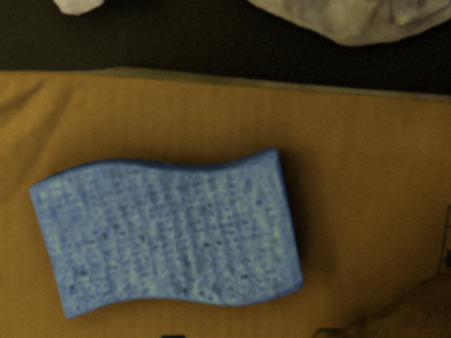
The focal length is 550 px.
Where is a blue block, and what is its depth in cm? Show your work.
Position in the image: (182, 245)
Edges: (44, 242), (292, 223)
Size in the image = √((292 - 44)² + (242 - 223)²) = 249 px
Physical size ≈ 10.6 cm
Distance = focal length · physical size / size in the image = 550 · 10.6 / 249 = 23.4 cm
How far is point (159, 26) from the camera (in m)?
0.486
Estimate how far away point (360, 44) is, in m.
0.483
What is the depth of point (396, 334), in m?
0.223
